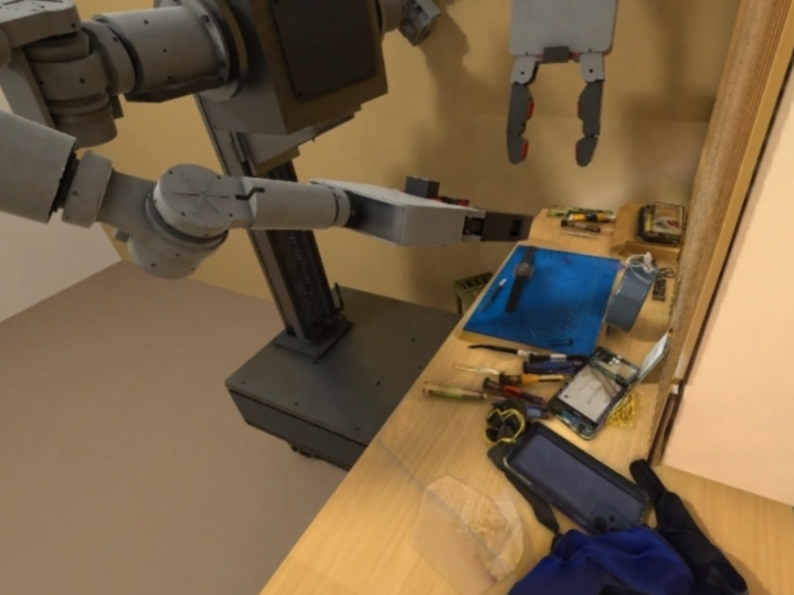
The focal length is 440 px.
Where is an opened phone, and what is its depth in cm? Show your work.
Location: (586, 388)
Edges: (574, 374), (616, 408)
Size in pixels = √((616 - 574)² + (408 - 374)²) = 54 px
Real size ≈ 7.7 cm
Distance from the camera = focal length · real size / size in pixels = 440 · 7.7 / 54 = 62.7 cm
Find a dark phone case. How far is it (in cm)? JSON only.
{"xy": [559, 475], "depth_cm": 54.7}
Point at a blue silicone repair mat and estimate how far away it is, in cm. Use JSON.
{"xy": [585, 291], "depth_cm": 85.4}
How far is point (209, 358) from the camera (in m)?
1.955
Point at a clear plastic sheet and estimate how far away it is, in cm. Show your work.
Location: (444, 528)
Edges: (425, 486), (511, 572)
Size in pixels = √((511 - 425)² + (572 - 486)²) = 122 px
Real size ≈ 13.7 cm
Distance from the camera = focal length · real size / size in pixels = 440 · 13.7 / 122 = 49.4 cm
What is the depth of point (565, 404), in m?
0.628
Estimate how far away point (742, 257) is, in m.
0.372
